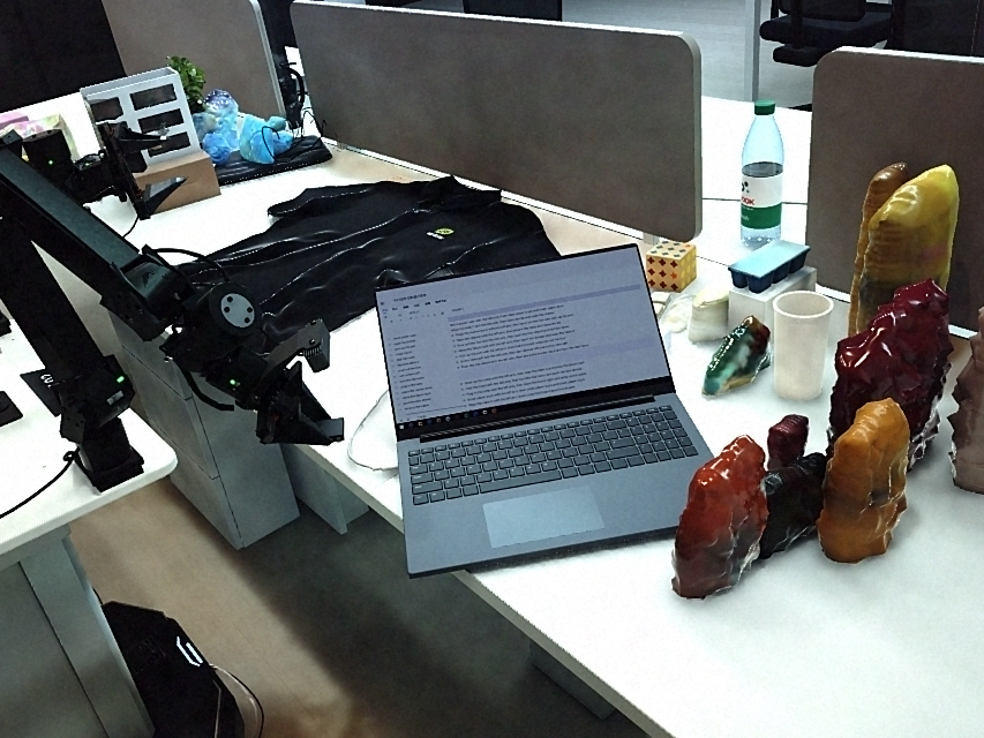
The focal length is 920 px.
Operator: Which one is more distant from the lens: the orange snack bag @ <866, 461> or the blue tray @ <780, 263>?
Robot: The blue tray
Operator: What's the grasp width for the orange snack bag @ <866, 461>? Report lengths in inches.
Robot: Approximately 3.0 in
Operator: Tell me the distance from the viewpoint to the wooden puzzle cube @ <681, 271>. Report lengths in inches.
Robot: Approximately 53.6 in
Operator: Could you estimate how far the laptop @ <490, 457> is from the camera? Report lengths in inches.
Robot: Approximately 42.0 in
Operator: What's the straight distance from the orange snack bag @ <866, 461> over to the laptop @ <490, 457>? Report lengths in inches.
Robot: Approximately 16.2 in
